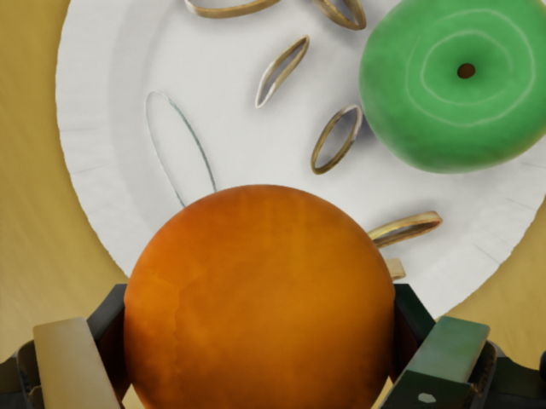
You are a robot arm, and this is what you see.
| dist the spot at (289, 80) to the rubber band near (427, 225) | 0.09 m. |
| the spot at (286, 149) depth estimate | 0.27 m. |
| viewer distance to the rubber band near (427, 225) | 0.27 m. |
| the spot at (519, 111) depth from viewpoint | 0.19 m. |
